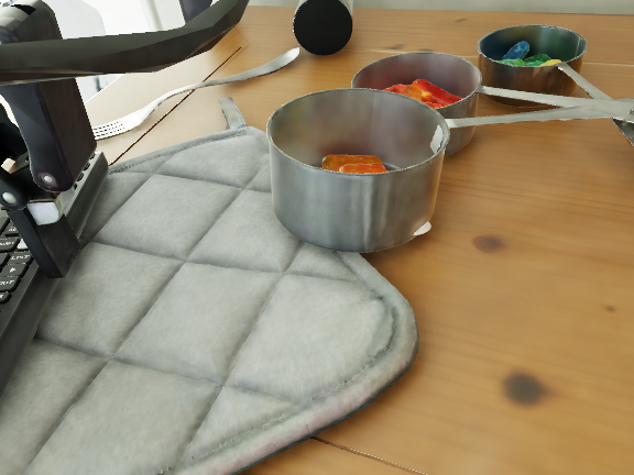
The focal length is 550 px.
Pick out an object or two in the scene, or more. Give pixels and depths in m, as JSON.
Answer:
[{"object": "red food", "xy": [427, 92], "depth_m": 0.335}, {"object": "fork", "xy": [279, 63], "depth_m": 0.419}, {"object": "large steel measuring cup", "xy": [313, 203], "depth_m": 0.235}]

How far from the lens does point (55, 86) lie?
18.2 centimetres

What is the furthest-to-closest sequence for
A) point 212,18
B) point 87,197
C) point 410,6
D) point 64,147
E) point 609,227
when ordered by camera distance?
point 410,6 → point 87,197 → point 609,227 → point 64,147 → point 212,18

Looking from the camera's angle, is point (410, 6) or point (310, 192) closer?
point (310, 192)

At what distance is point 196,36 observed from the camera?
0.079 meters

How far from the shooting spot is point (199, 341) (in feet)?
0.698

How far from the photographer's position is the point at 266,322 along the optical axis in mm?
217

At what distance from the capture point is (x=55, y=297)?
24.2 cm

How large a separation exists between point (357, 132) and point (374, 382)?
5.93 inches

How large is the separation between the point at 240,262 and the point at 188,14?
0.321 metres

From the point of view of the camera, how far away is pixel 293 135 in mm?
284

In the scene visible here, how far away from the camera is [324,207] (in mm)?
234

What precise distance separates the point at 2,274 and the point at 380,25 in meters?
0.351

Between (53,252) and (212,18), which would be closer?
(212,18)

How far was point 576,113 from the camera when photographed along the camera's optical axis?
26.1 centimetres

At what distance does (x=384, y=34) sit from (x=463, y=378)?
0.323 metres

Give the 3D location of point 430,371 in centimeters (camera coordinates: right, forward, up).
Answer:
(4.3, 20.7, -5.0)

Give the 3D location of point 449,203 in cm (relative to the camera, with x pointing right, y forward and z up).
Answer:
(6.7, 27.8, 1.7)
